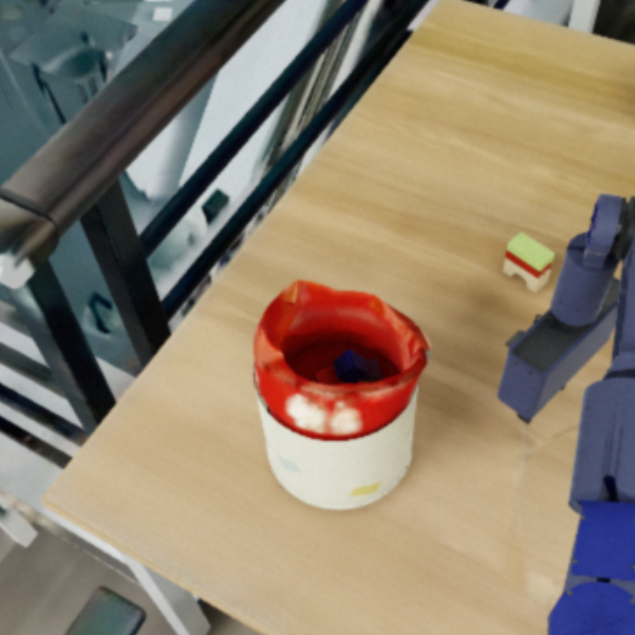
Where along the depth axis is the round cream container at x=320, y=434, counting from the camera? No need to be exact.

87 centimeters.

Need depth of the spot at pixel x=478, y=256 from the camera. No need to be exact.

124 centimeters.

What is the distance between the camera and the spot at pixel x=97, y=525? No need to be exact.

100 centimeters.

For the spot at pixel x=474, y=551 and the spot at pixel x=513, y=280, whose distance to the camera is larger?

The spot at pixel x=513, y=280.

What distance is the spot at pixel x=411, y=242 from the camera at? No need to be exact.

126 centimeters.

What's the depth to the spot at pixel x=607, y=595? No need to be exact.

52 centimeters.

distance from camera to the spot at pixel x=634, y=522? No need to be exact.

54 centimeters.

